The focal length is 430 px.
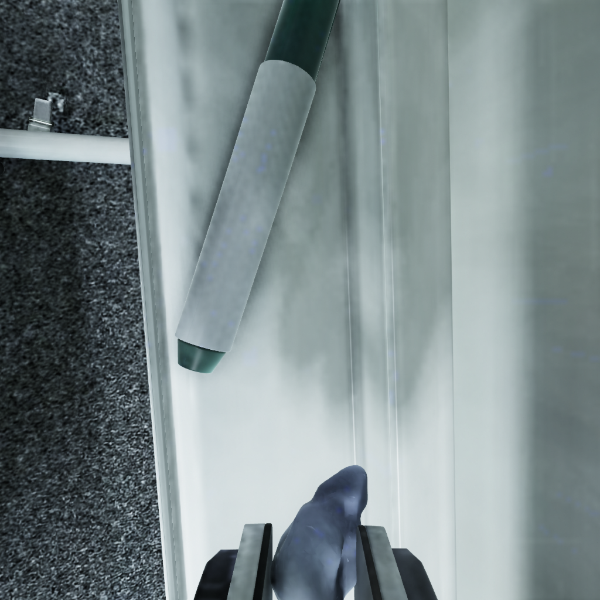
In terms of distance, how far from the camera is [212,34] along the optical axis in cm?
13.7

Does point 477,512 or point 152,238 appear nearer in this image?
point 152,238

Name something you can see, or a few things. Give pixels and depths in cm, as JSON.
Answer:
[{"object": "green capped white marker", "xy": [276, 143], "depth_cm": 12.8}]

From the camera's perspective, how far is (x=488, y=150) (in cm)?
48.2

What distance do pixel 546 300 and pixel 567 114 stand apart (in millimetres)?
174

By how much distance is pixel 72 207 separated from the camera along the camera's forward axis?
709mm

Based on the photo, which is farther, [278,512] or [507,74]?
[507,74]

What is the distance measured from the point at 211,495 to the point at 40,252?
2.274 feet

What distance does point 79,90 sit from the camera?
2.299ft

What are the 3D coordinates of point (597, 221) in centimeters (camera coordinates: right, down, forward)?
(26.0, -6.8, 37.2)

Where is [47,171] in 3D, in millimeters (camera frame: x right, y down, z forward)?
(-411, -208, 694)

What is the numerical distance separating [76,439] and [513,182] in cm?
76.8

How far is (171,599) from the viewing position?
0.137 metres

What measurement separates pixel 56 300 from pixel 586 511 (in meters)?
0.769

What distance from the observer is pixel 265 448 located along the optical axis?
153 mm

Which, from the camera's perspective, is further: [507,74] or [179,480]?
[507,74]

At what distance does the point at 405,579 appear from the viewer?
3.45 inches

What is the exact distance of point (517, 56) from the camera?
1.436 feet
